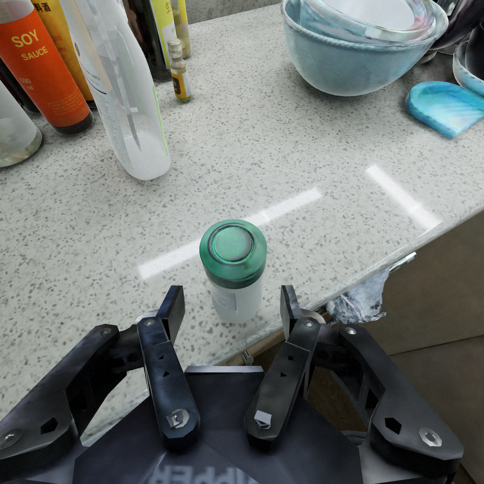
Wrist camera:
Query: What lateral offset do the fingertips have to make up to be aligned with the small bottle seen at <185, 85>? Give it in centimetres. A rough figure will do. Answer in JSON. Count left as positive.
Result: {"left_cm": 8}
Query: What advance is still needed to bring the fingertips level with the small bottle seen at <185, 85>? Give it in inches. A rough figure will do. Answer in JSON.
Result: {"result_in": 11}
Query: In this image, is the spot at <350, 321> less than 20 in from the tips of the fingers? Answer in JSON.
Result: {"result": true}
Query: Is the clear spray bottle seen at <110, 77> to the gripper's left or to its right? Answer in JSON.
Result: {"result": "left"}
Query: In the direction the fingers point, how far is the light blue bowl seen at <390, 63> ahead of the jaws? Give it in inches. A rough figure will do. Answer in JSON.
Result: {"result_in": 9}
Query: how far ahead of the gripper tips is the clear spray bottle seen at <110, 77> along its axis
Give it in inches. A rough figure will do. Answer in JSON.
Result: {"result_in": 4}
